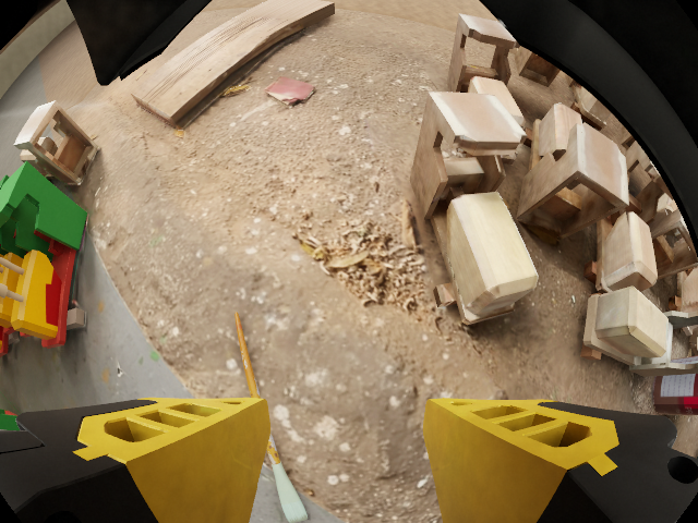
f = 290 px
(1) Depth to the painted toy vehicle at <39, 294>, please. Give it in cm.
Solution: Approx. 25.0 cm.
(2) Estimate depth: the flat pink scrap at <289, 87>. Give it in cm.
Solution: Approx. 47.8 cm.
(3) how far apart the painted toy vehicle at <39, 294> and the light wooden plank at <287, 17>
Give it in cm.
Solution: Approx. 77.9 cm.
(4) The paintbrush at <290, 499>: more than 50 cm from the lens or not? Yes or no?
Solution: No.
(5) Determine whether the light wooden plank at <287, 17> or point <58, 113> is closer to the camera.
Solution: Point <58, 113>.
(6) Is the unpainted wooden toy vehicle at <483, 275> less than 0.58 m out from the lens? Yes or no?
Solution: Yes.
